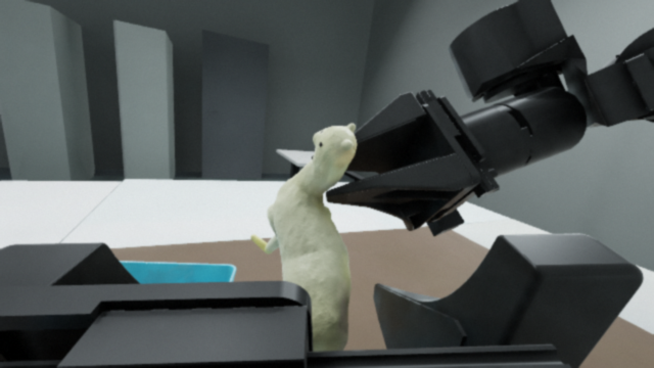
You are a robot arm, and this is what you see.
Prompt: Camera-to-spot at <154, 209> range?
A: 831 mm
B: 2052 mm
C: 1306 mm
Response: A: 831 mm

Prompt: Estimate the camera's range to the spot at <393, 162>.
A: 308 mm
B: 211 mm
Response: B: 211 mm

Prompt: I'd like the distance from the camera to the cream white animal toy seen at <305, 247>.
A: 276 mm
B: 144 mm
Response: B: 144 mm

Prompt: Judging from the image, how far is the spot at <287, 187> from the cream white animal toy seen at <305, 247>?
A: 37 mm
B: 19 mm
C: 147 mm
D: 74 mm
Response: A: 37 mm

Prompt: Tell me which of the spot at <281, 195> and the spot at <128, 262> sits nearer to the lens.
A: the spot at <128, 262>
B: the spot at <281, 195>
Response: B: the spot at <281, 195>

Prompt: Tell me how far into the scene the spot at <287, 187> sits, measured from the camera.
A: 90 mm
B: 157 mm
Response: B: 157 mm

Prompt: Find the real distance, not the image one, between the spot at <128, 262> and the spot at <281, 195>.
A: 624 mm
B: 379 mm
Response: B: 379 mm

